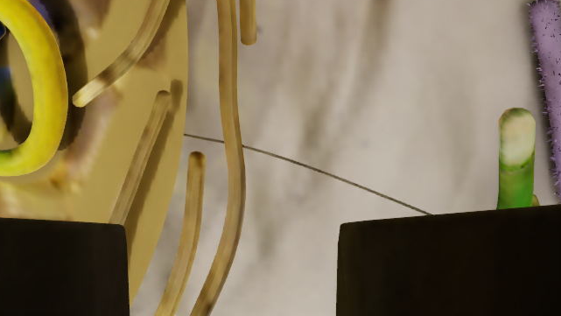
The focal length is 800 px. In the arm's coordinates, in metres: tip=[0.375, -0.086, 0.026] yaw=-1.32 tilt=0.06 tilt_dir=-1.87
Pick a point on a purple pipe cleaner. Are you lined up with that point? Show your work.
Purple pipe cleaner: pixel (546, 31)
Spot straight below the gripper: (226, 152)
Error right in the image ~ 0.077 m
Error up in the image ~ 0.009 m
Image right, in the arm's axes = (cos(yaw), sin(yaw)) = (cos(-1.32), sin(-1.32)) = (0.248, -0.969)
Image up, in the arm's axes = (-sin(yaw), cos(yaw)) = (0.969, 0.248)
Move = error right * image right + error up * image up = 0.077 * (0.248, -0.969) + 0.009 * (0.969, 0.248) = (0.028, -0.072) m
New position = tip + move = (0.375, -0.086) + (0.028, -0.072) = (0.403, -0.158) m
Length of the move = sqrt(0.028**2 + (-0.072)**2) = 0.077 m
Lined up (within 0.02 m)? 0.077 >= 0.02, so no
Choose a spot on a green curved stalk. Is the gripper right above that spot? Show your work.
Green curved stalk: pixel (510, 170)
Spot straight below the gripper: (226, 152)
Error right in the image ~ 0.062 m
Error up in the image ~ -0.018 m
Image right, in the arm's axes = (cos(yaw), sin(yaw)) = (cos(-1.32), sin(-1.32)) = (0.248, -0.969)
Image up, in the arm's axes = (-sin(yaw), cos(yaw)) = (0.969, 0.248)
Move = error right * image right + error up * image up = 0.062 * (0.248, -0.969) + (-0.018) * (0.969, 0.248) = (-0.002, -0.065) m
New position = tip + move = (0.375, -0.086) + (-0.002, -0.065) = (0.373, -0.151) m
Length of the move = sqrt((-0.002)**2 + (-0.065)**2) = 0.065 m
Lined up (within 0.02 m)? 0.065 >= 0.02, so no
